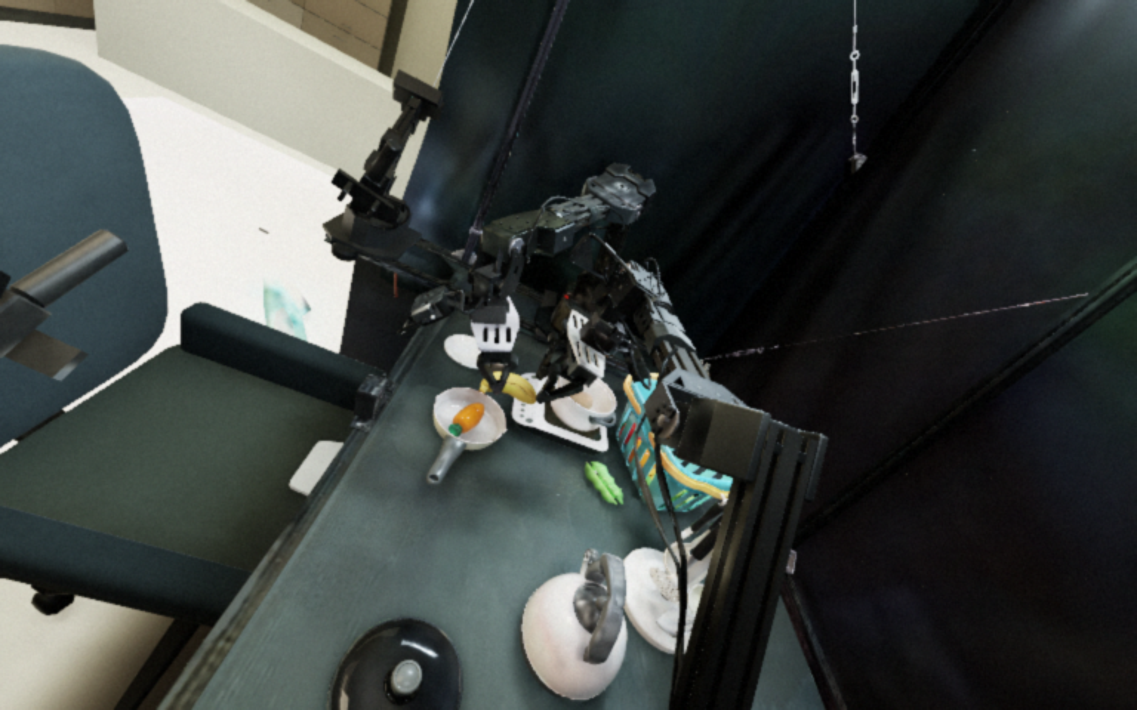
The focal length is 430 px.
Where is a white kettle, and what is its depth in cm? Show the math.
Position in the image: (594, 667)
Edges: (520, 625), (626, 625)
Size in pixels = 626 - 520 = 106 px
Real size ~ 12.0 cm
Depth = focal length * real size / size in pixels = 430 * 12.0 / 106 = 48.7 cm
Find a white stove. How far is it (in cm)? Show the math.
Position in the image: (589, 443)
Edges: (512, 408), (606, 442)
Size in pixels = sqrt((606 - 512)**2 + (442 - 408)**2) = 100 px
Real size ~ 18.1 cm
Depth = focal length * real size / size in pixels = 430 * 18.1 / 100 = 77.8 cm
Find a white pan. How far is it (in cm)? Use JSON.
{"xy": [484, 432], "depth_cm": 70.3}
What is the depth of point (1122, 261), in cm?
52.3
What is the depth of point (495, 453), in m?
0.684
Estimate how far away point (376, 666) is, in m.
0.397
